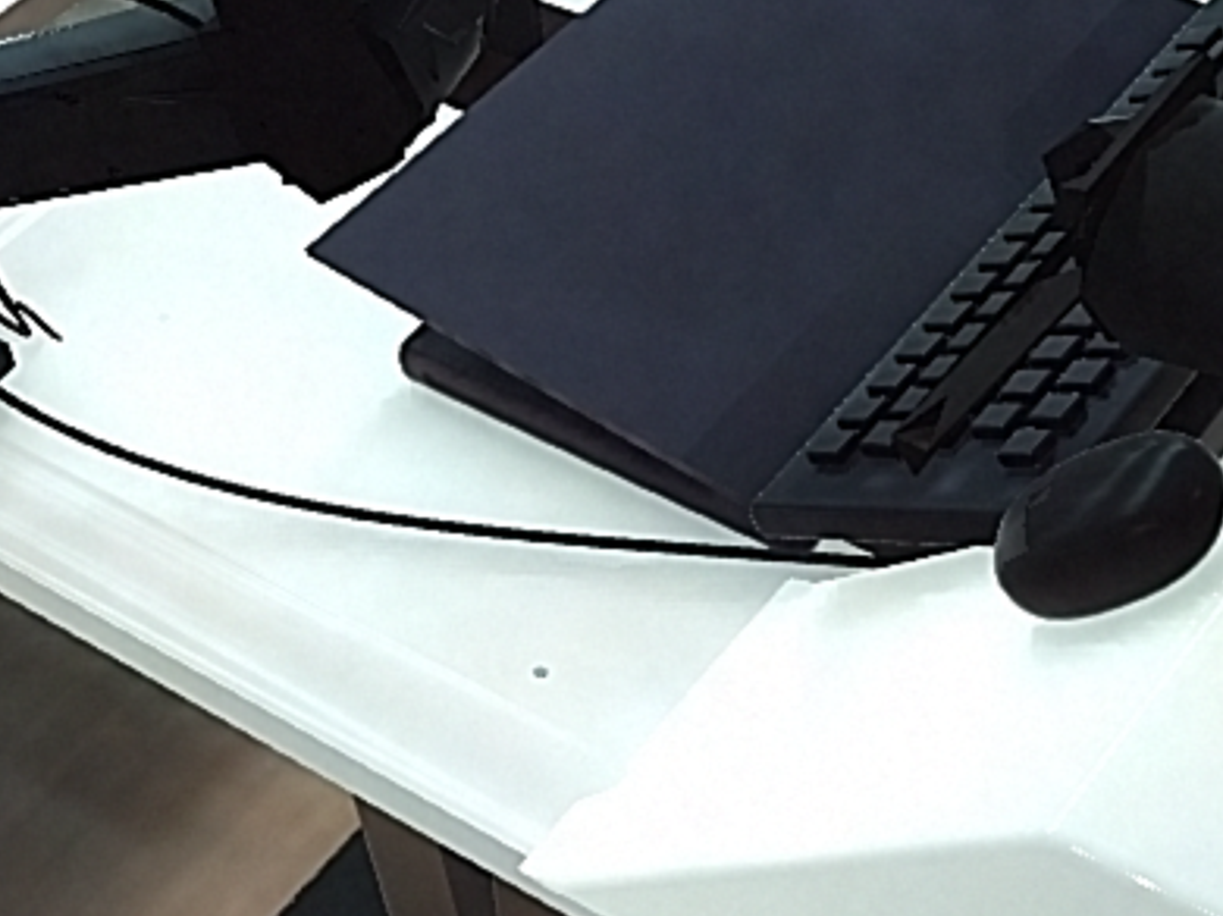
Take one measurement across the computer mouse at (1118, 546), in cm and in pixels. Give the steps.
Real span ≈ 4.6 cm
Edges: (1081, 454), (1141, 602)
Apparent span = sqrt((1141 - 1081)^2 + (602 - 454)^2) = 160 px
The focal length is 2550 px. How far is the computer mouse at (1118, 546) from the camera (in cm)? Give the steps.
Depth = focal length * real span / apparent span = 2550 * 4.6 / 160 = 73.3 cm
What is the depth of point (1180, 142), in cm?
55.9
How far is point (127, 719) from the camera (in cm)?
187.6
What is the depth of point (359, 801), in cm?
128.2
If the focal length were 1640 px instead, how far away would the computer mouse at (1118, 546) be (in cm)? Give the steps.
Depth = focal length * real span / apparent span = 1640 * 4.6 / 160 = 47.1 cm
